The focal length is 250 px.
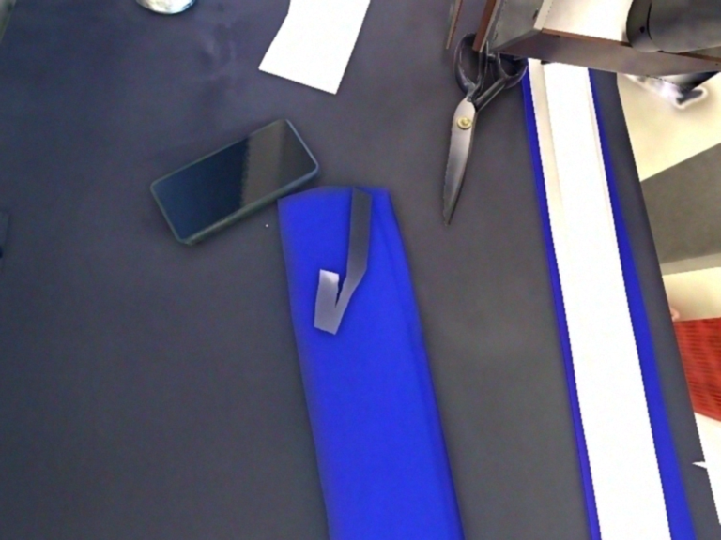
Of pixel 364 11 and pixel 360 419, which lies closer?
pixel 360 419

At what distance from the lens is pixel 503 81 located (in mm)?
302

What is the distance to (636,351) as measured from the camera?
0.833ft

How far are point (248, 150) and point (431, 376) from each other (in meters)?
0.30

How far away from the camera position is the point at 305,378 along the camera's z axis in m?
0.23

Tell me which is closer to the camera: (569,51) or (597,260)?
(569,51)

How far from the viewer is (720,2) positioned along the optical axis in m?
0.12

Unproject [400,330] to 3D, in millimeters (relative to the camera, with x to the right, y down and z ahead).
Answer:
(38, 58, 244)

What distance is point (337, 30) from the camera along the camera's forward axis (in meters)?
0.32

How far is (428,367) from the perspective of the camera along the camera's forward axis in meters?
0.24

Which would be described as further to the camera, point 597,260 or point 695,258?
point 695,258

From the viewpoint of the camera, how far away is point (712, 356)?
0.86 m

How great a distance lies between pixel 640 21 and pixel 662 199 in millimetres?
370

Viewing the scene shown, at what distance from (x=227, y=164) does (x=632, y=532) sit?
1.666 ft

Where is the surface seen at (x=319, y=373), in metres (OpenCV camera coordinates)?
(-0.037, 0.095, 0.234)

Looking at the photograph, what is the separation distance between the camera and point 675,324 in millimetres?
962

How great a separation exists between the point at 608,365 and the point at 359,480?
260 mm
